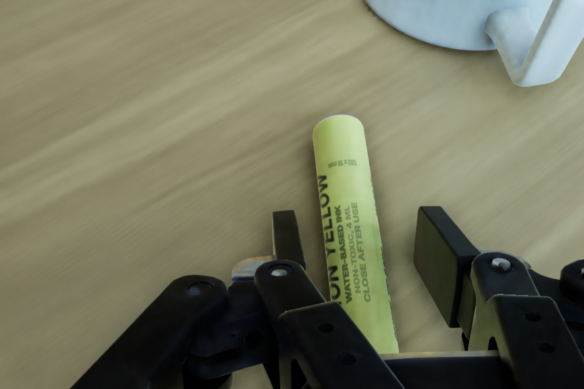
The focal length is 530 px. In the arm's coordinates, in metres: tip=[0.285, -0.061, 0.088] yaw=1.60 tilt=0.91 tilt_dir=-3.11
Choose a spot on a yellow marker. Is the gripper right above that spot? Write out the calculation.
Yellow marker: at (335, 147)
Where the gripper would land: (350, 244)
Error right in the picture ~ -0.004 m
Error up in the picture ~ 0.028 m
Picture right, in the arm's axes = (cos(yaw), sin(yaw)) = (cos(1.60), sin(1.60)) = (-0.029, 1.000)
Picture up, in the arm's axes = (-sin(yaw), cos(yaw)) = (-1.000, -0.029)
Move = error right * picture right + error up * picture up = -0.004 * (-0.029, 1.000) + 0.028 * (-1.000, -0.029) = (-0.028, -0.005) m
Goal = tip + move = (0.285, -0.061) + (-0.028, -0.005) = (0.257, -0.066) m
Distance to move = sqrt((-0.028)**2 + (-0.005)**2) = 0.028 m
Lined up (within 0.02 m)? 0.028 >= 0.02, so no
